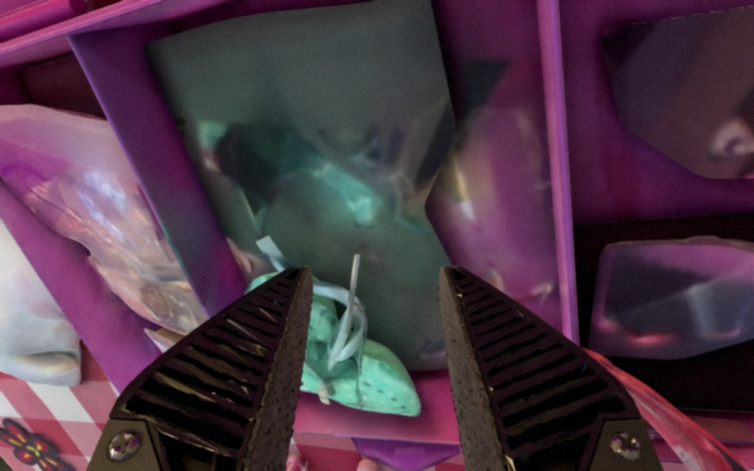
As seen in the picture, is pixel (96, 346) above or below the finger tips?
below
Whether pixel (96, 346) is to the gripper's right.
no
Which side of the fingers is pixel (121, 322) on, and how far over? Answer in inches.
left: 5.0 in
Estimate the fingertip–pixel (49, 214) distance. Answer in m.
roughly 0.155 m
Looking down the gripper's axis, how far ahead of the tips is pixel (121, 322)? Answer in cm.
roughly 6.2 cm
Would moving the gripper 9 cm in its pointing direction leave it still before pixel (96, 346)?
no
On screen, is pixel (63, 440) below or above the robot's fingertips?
below
